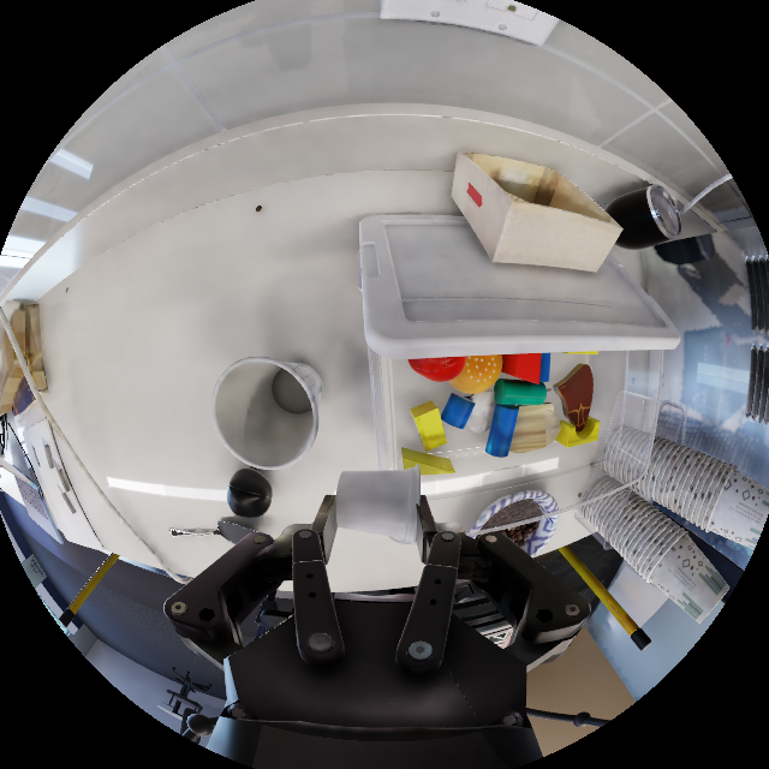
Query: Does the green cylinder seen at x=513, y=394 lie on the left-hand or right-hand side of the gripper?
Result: Right.
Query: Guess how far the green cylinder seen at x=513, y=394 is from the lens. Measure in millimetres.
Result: 287 mm.
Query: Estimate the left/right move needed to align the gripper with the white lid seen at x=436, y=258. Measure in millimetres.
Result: 48 mm right.
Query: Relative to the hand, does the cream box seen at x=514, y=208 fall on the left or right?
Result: Right.
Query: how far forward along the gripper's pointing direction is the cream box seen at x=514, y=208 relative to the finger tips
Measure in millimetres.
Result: 38 mm.
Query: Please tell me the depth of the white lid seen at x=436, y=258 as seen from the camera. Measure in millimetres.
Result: 216 mm.
